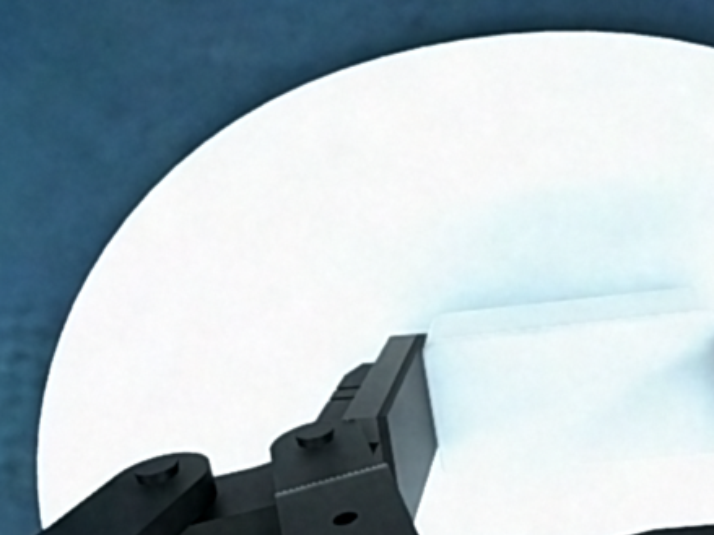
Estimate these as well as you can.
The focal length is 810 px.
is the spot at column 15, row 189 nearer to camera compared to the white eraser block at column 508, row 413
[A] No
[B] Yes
[A]
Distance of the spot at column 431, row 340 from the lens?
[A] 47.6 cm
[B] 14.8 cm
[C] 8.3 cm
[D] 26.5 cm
[B]
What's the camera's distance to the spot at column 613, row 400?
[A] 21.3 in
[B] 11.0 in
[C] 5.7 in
[C]
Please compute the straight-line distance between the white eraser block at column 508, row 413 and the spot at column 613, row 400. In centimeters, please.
2.0 cm
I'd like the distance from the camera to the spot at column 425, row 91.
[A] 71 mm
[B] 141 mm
[B]
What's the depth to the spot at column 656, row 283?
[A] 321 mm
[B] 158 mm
[B]
